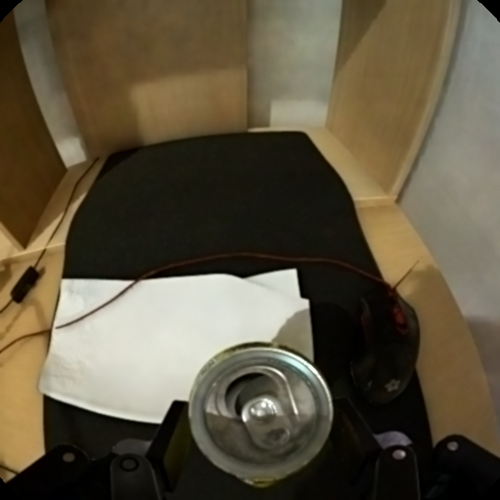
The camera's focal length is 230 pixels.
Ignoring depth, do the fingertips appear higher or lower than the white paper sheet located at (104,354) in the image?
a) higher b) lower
b

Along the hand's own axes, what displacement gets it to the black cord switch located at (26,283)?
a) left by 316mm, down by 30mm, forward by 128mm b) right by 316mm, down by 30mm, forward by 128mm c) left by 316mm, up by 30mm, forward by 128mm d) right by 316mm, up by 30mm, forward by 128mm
c

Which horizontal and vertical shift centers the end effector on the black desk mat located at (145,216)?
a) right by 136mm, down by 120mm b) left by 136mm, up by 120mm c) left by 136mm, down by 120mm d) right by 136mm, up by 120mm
b

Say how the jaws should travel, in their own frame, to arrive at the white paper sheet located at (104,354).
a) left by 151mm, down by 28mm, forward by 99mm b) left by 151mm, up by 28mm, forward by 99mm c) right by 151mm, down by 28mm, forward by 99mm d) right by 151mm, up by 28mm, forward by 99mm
a

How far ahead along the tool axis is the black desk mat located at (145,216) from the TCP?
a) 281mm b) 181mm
b

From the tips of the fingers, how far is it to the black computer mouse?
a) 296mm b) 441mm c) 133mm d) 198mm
c

